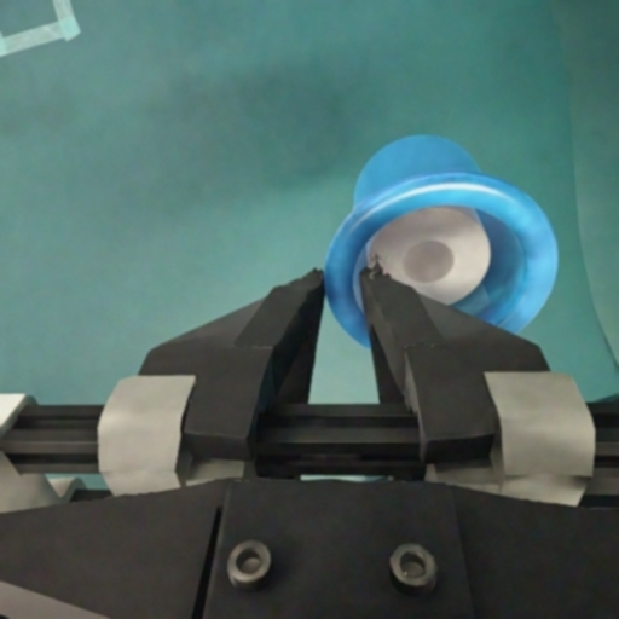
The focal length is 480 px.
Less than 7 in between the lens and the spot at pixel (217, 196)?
No.

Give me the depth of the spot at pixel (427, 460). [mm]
77 mm.

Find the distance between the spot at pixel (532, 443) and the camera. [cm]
7.4 cm.

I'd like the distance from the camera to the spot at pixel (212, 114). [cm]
34.8 cm.

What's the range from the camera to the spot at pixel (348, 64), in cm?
34.9 cm.

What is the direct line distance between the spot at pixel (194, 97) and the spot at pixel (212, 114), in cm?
1.8 cm.

